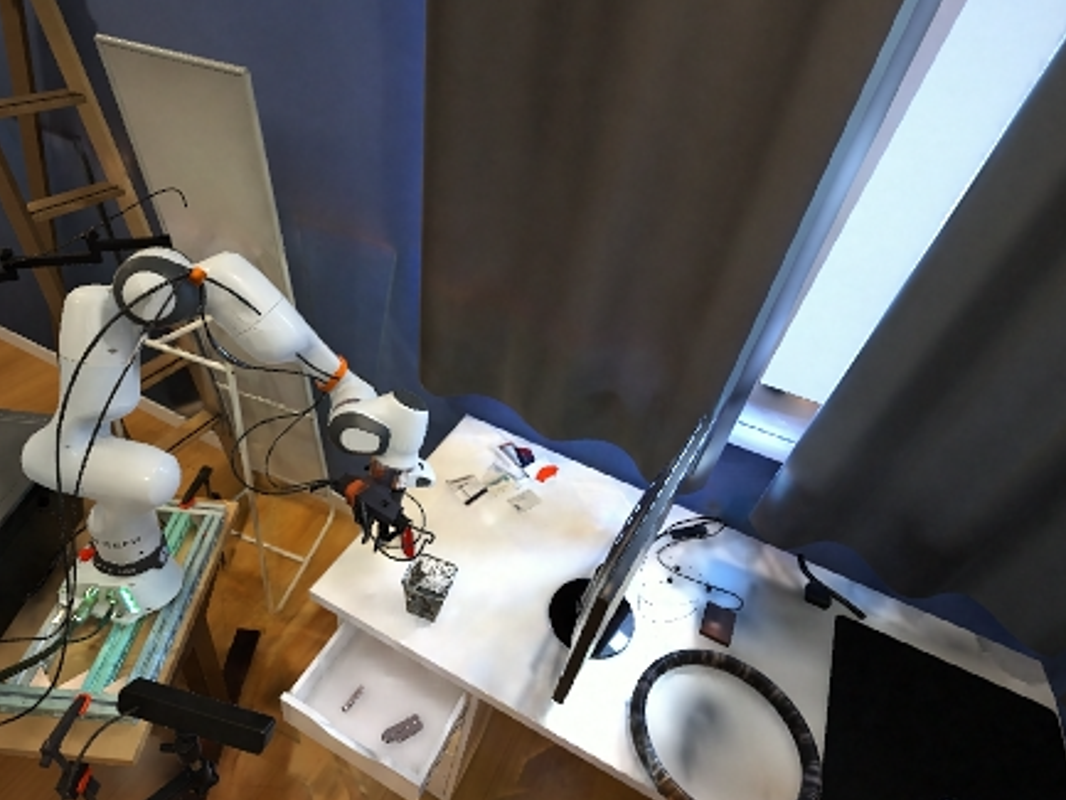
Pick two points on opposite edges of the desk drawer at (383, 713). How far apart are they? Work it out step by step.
Physical size ≈ 32.5 cm
Edge pixels: (307, 669), (445, 750)
Size in pixels = sqrt((445 - 307)^2 + (750 - 669)^2) = 160 px
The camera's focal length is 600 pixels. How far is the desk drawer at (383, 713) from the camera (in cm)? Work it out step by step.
Depth = focal length * physical size / size in pixels = 600 * 32.5 / 160 = 121.9 cm
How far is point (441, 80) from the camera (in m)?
1.196
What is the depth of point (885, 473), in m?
1.289
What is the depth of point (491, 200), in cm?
136.6
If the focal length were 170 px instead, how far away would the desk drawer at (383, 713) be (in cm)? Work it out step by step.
Depth = focal length * physical size / size in pixels = 170 * 32.5 / 160 = 34.5 cm
